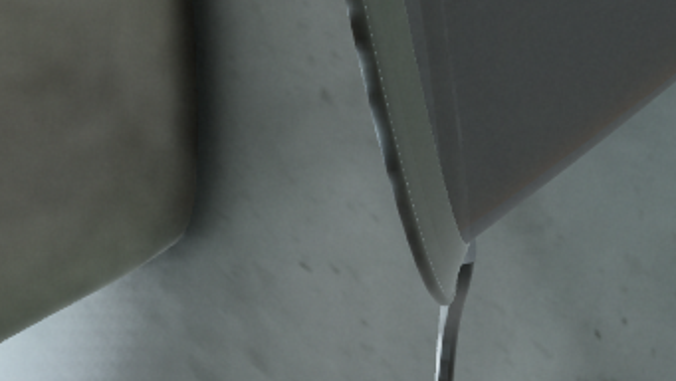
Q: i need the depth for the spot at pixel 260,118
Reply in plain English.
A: Roughly 21.0cm from the viewpoint.
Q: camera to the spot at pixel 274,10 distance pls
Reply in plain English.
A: Estimated at 20.3cm.
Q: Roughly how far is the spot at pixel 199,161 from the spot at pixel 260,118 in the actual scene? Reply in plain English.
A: My estimate is 2.0cm.
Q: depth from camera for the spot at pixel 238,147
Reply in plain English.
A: Maybe 21.6cm.
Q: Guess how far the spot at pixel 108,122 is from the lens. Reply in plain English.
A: Depth: 20.0cm.
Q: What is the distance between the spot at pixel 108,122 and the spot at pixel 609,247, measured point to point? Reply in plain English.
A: Somewhere around 8.7cm.
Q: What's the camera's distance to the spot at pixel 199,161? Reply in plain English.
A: Close to 22.4cm.
